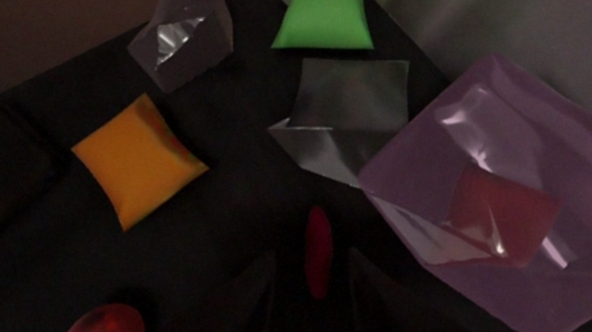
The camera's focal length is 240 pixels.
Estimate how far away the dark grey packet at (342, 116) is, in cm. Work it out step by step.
Physical span ≈ 8.4 cm
Edges: (313, 172), (371, 61)
Span in the image = sqrt((371 - 313)^2 + (172 - 61)^2) = 125 px
Distance from the camera = focal length * physical span / span in the image = 240 * 8.4 / 125 = 16.1 cm
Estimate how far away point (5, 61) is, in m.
0.166
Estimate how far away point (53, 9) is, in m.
0.158
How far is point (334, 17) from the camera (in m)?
0.153
